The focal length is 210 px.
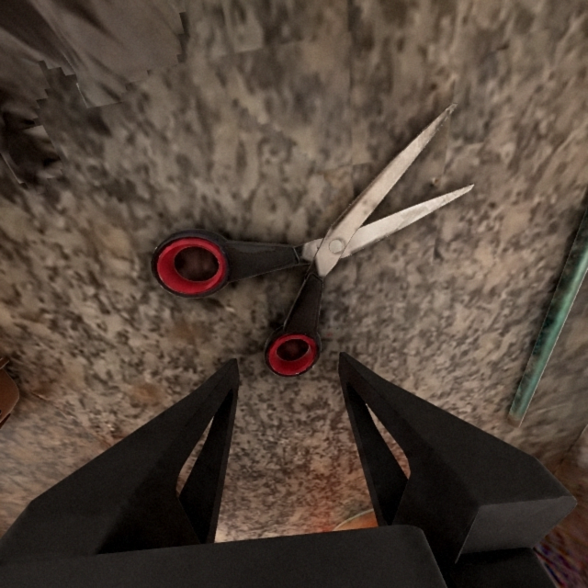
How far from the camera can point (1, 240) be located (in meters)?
0.09

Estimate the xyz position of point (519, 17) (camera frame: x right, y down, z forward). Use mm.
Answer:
(74, -91, 70)

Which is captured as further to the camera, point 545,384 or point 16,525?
point 545,384

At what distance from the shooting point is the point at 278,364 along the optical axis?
0.12 meters

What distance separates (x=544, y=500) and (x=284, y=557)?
0.04 meters

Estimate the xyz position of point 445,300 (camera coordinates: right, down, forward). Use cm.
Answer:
(8.1, 0.4, 11.4)

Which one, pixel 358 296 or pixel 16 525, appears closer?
pixel 16 525

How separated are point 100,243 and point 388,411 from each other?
0.13 meters

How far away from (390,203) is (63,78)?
0.407 feet

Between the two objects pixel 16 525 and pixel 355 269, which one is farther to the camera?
pixel 355 269

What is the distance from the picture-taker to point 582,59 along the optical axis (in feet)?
0.24

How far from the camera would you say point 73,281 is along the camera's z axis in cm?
9.9

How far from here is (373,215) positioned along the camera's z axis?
9.3 cm

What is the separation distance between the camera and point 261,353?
122mm

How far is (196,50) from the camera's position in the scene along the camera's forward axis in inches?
2.71

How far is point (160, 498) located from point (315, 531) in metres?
0.28

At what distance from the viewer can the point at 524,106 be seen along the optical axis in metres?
0.08
